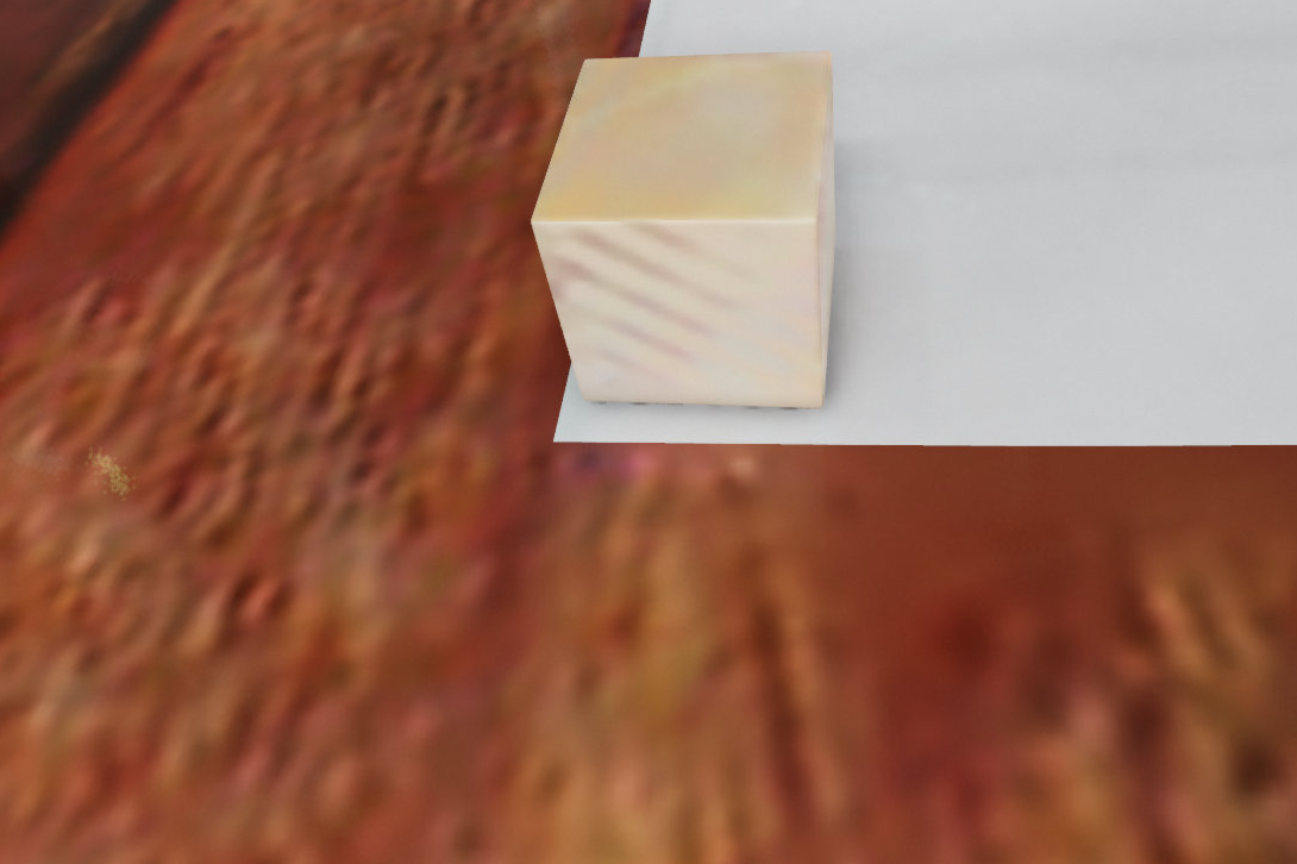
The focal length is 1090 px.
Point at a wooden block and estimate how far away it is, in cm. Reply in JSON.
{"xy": [728, 154], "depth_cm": 11.6}
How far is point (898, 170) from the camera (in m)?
0.157
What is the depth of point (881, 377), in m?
0.132
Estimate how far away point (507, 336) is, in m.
0.146
